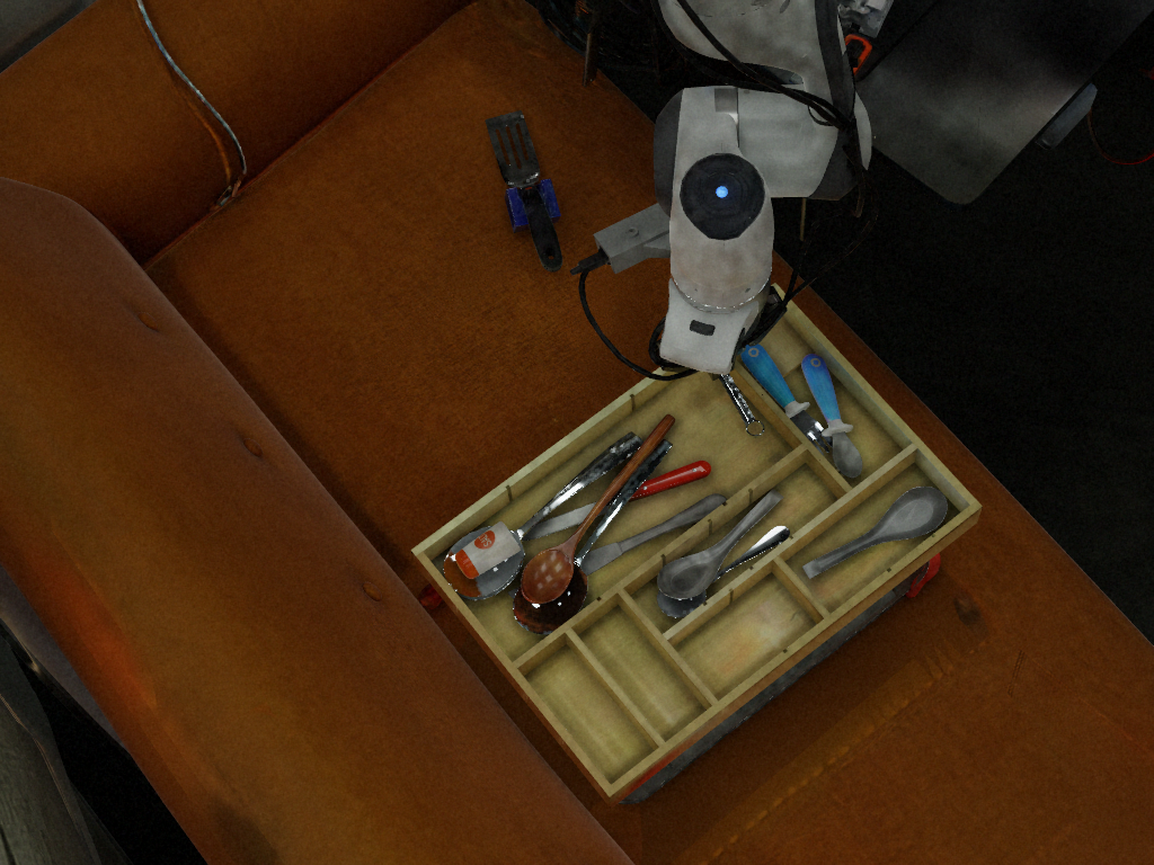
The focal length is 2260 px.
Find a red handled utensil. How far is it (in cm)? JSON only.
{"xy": [683, 478], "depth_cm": 216.5}
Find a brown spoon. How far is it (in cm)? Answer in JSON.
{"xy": [538, 582], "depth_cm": 212.0}
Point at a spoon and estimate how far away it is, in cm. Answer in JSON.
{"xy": [694, 581], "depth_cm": 212.4}
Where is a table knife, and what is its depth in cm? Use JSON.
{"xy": [710, 501], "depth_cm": 215.5}
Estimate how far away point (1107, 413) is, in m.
2.82
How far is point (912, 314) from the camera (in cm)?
287.2
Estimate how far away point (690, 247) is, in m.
1.86
